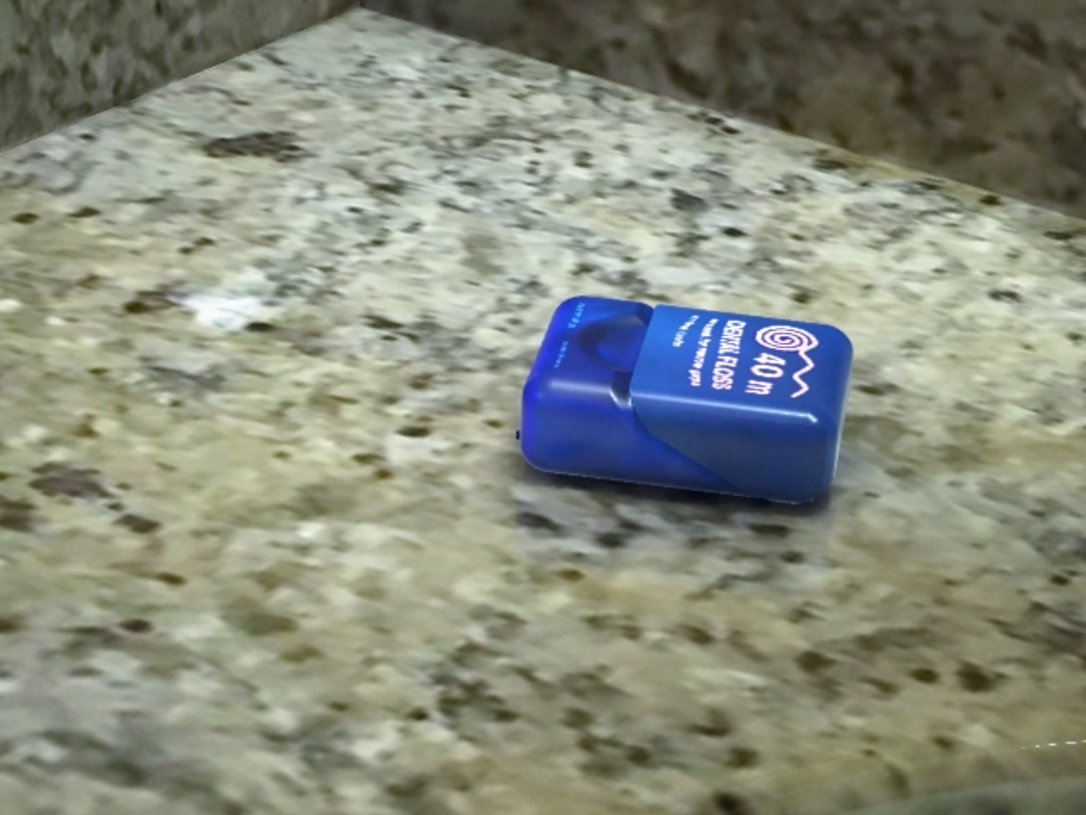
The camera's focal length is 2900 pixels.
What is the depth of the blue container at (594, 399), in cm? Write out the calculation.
Actual size ≈ 5.2 cm
Opposite edges: (528, 377), (844, 418)
Size in pixels = √((844 - 528)² + (418 - 377)²) = 319 px
Depth = focal length · actual size / size in pixels = 2900 · 5.2 / 319 = 47.3 cm
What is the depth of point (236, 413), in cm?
49.4
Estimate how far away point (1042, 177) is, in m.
0.586
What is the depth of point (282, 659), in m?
0.426
